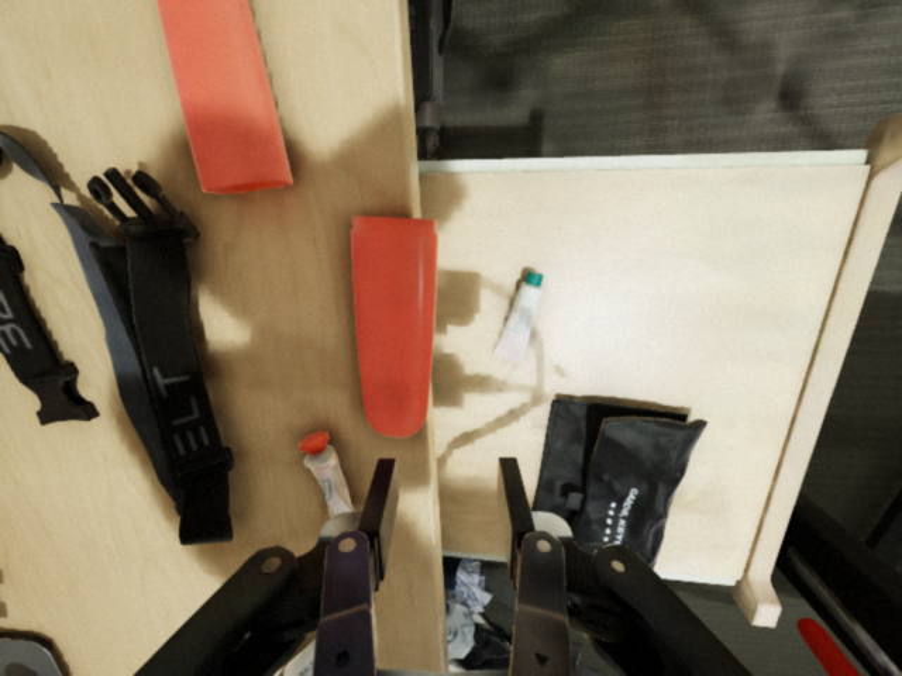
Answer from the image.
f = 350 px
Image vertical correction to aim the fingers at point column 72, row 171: Up.
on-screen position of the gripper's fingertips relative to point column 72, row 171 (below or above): Below.
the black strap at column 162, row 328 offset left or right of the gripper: Left by 0.154m.
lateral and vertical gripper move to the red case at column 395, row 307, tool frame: Left by 0.026m, up by 0.061m.
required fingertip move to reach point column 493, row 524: Right by 0.041m, down by 0.160m, forward by 0.132m.
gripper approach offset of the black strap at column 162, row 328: 0.059m.
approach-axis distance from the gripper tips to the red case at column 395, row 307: 0.049m.
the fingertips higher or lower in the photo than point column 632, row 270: Lower.
